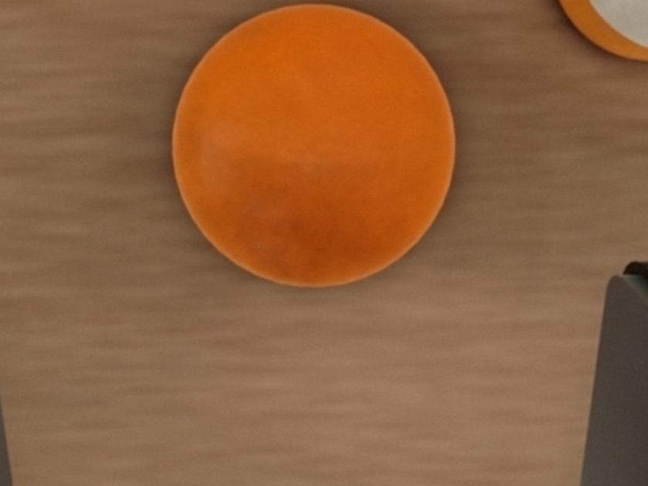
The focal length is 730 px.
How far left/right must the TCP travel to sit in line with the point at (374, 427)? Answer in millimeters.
Right by 15 mm
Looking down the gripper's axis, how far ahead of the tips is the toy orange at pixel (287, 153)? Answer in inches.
1.3 in
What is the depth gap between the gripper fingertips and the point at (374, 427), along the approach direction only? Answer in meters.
0.065 m
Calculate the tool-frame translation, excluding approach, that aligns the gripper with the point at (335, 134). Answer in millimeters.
Right by 5 mm / up by 19 mm
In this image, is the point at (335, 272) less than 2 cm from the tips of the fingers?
No
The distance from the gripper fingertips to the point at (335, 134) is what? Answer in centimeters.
3.9 cm
